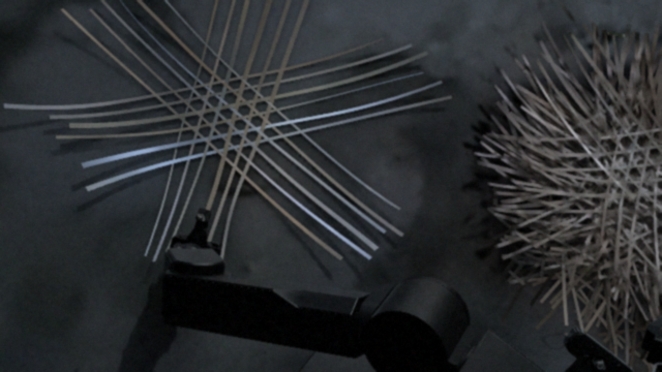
How far back from the lens is the point at (x=188, y=195)? I need it in m. Round it. Format: JSON
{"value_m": 1.8}
How far back from the lens is the point at (x=156, y=18)? I need it in m. Round it. Format: JSON
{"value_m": 1.9}
How far back from the lens is the point at (x=247, y=285)? I need it in m. Round it. Format: JSON
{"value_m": 1.2}
How far back from the lens is the point at (x=558, y=185)? I need it in m. Round it. Format: JSON
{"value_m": 1.9}
How far back from the lens is the point at (x=528, y=277)? I need it in m. Round it. Format: JSON
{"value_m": 1.8}
How far back from the lens is the point at (x=455, y=357)? I need it in m. Round it. Format: JSON
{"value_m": 1.0}
